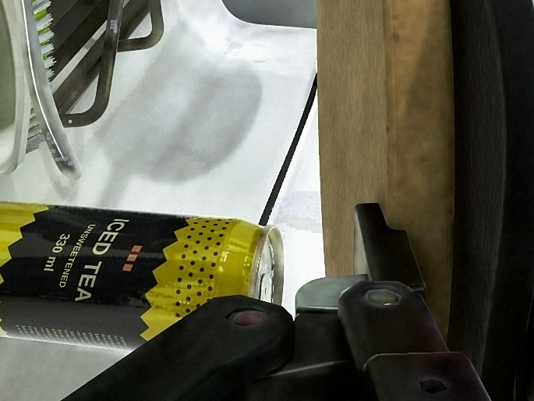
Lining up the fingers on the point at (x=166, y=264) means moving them 64 mm left and 70 mm down.
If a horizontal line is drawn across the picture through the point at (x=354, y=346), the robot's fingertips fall above it.
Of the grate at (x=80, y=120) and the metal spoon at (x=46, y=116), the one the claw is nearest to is the metal spoon.
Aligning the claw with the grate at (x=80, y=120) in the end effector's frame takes 120 mm left and 53 mm down.
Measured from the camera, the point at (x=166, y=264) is 338 mm away.
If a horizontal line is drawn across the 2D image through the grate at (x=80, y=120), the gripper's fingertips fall below it.
